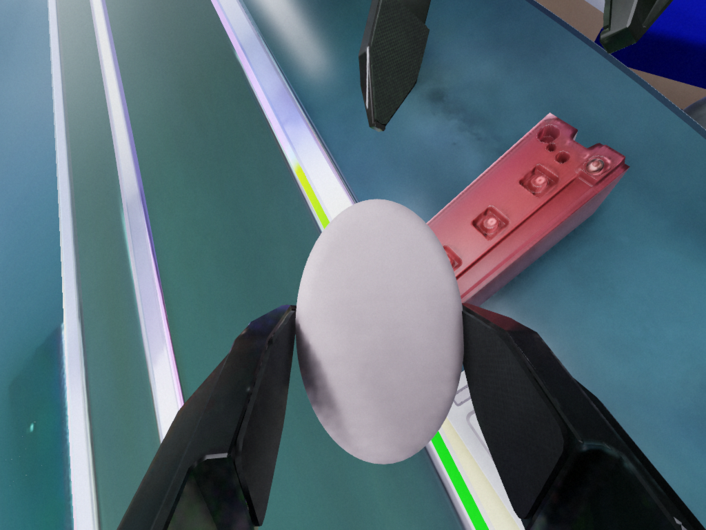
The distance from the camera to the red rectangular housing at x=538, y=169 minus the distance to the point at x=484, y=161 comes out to -8.0 centimetres.
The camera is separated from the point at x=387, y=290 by 9.1 centimetres.
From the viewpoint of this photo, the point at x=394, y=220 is 9.6 centimetres away.
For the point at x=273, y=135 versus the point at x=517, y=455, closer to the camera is the point at x=517, y=455.
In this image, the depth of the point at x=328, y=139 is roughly 34.6 centimetres.
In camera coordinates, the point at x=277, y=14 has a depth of 43.6 centimetres.
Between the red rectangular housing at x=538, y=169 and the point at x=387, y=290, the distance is 15.7 centimetres.
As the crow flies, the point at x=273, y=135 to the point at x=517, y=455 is 40.2 centimetres.
